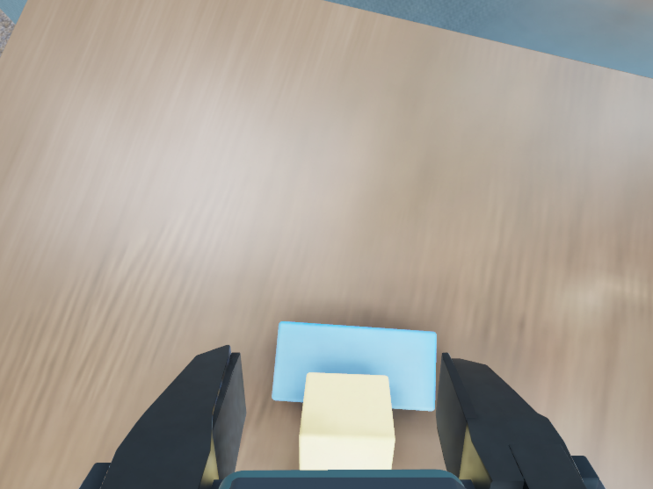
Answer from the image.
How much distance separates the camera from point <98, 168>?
22.6 centimeters, roughly.

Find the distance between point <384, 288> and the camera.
20.9 centimeters from the camera.

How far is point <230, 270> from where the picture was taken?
Its depth is about 21.2 centimeters.

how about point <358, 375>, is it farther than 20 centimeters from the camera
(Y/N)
N.

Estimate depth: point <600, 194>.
About 21.8 centimeters.

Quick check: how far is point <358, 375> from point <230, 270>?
Roughly 8.2 centimeters.

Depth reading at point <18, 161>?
Approximately 22.7 centimeters.

